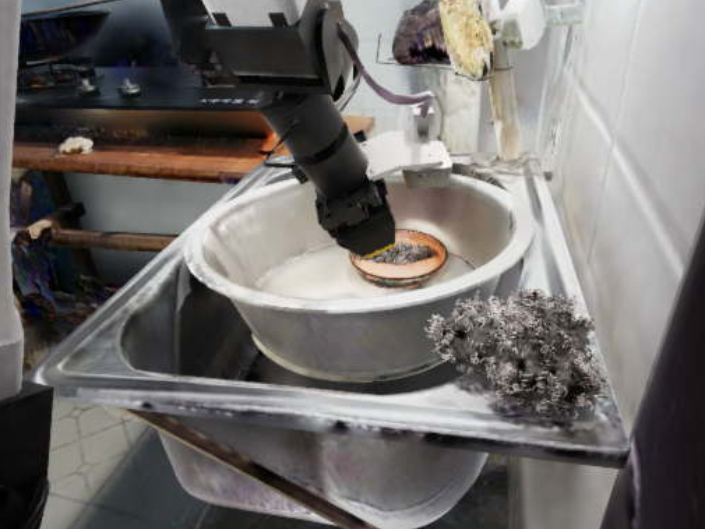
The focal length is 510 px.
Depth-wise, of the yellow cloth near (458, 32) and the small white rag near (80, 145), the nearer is the yellow cloth.
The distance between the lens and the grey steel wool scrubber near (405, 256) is 64.7 cm.
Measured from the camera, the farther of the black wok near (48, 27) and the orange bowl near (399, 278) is the black wok.
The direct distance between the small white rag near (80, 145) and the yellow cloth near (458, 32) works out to 72.1 cm.
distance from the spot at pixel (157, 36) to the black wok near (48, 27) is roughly 28.4 cm
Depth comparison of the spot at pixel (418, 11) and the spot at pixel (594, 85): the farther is the spot at pixel (418, 11).
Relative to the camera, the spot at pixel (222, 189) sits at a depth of 138.0 cm.
